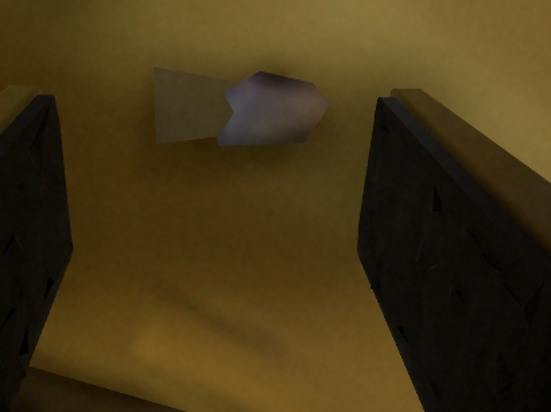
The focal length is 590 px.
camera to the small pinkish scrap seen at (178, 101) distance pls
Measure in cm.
In camera coordinates, the small pinkish scrap seen at (178, 101) has a depth of 12.2 centimetres.

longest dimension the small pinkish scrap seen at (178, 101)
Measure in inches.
At full length, the small pinkish scrap seen at (178, 101) measures close to 1.4 inches.

